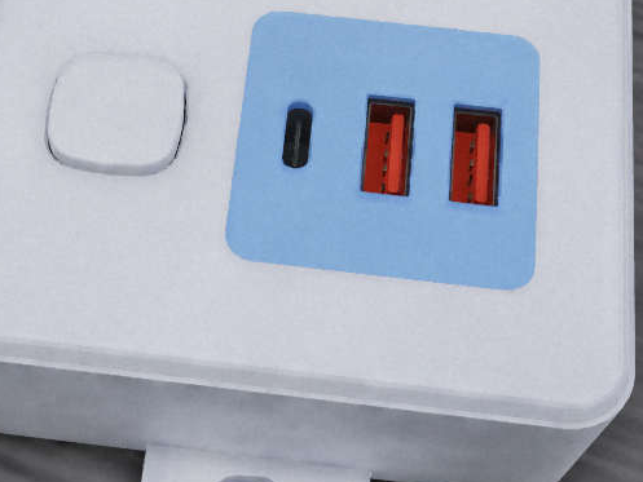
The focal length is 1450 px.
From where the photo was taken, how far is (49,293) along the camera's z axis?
155 mm

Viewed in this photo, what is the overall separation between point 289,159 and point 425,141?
0.018 meters

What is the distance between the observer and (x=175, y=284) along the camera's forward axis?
157mm

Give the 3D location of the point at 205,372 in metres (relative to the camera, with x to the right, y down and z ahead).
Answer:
(-0.012, 0.014, 0.154)

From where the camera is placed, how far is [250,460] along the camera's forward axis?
0.175 meters

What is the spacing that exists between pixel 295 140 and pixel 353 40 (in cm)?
1.5

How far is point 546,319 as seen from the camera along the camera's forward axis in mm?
159

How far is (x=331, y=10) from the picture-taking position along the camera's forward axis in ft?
0.578

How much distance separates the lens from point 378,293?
159 mm

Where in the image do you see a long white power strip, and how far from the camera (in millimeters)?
[432,262], 161 millimeters

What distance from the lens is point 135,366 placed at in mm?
154

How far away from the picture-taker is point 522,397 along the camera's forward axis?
0.507 ft

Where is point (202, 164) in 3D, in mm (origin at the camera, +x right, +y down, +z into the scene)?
(-14, -9, 165)
